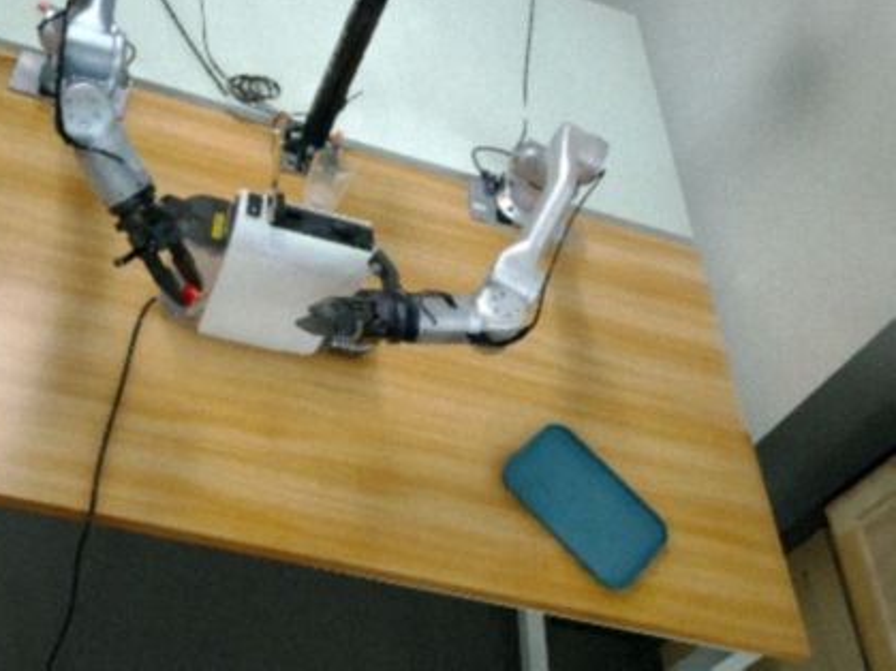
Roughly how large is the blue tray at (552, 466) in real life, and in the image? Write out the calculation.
True size ≈ 23.7 cm
Opposite edges: (525, 444), (646, 565)
Apparent size = √((646 − 525)² + (565 − 444)²) = 171 px
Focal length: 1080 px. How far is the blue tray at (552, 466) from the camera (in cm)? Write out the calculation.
Depth = focal length × true size ÷ apparent size = 1080 × 23.7 ÷ 171 = 149.7 cm
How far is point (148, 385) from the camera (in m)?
1.445
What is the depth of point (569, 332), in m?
1.791
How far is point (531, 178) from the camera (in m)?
1.850
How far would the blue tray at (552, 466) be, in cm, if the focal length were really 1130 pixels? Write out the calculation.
Depth = focal length × true size ÷ apparent size = 1130 × 23.7 ÷ 171 = 156.6 cm
